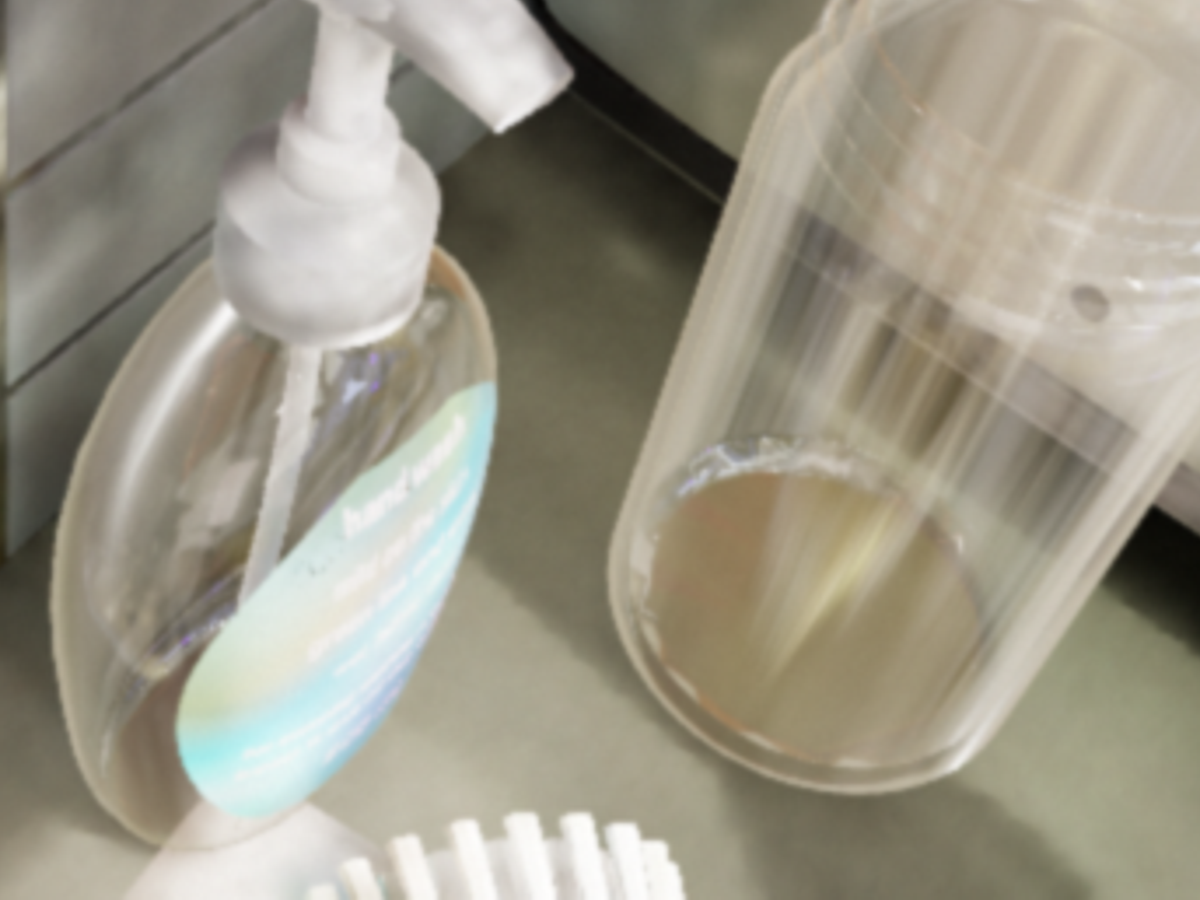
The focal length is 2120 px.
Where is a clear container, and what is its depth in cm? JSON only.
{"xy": [998, 106], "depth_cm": 35.7}
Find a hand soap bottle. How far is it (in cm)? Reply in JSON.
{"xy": [246, 663], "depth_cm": 29.4}
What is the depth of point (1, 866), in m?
0.34
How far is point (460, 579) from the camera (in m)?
0.40
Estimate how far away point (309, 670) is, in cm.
30.4
